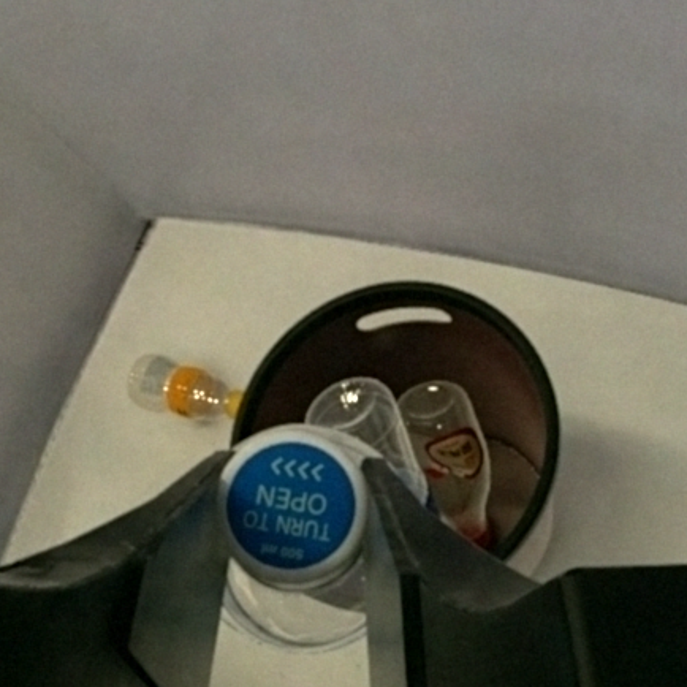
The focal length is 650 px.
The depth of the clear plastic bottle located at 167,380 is 69.1 cm.
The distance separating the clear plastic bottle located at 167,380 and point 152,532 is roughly 62.7 cm.
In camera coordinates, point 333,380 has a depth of 46.8 cm.
